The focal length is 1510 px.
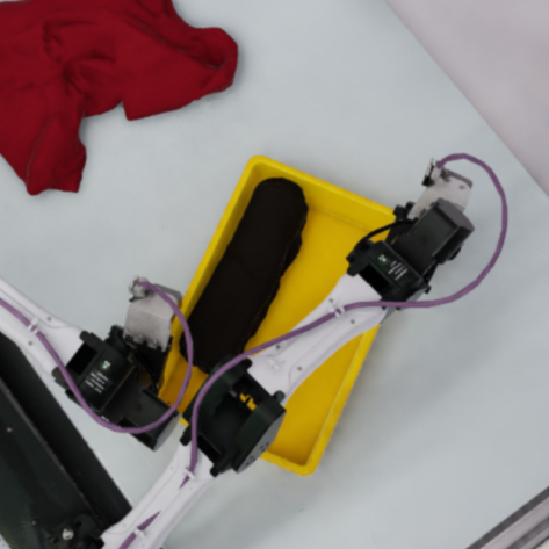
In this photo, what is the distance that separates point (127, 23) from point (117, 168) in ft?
0.658

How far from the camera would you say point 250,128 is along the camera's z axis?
6.956 feet

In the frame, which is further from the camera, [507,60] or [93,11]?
[93,11]

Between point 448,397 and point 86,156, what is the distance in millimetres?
602

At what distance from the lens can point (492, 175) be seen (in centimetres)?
174.6

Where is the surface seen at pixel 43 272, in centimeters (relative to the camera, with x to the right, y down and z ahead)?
(-31.6, -0.3, 206.6)

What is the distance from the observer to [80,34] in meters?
2.094

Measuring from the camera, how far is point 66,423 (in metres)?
2.037

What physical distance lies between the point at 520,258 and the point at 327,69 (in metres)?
0.383

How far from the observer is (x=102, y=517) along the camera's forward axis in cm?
200.0

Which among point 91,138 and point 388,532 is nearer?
point 388,532

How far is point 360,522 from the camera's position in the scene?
196.1 centimetres

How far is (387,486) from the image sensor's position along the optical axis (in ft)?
6.476

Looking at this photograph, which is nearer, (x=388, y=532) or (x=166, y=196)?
(x=388, y=532)

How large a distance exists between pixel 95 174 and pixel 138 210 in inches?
3.19

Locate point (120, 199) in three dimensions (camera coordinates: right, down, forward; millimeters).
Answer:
(-214, -104, 2094)

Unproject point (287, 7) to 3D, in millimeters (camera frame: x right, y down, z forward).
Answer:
(18, -382, 2172)

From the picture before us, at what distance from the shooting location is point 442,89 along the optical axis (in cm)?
213.1

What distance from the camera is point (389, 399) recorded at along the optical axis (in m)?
2.007

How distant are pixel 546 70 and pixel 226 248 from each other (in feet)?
1.596

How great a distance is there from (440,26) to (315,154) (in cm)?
24.5
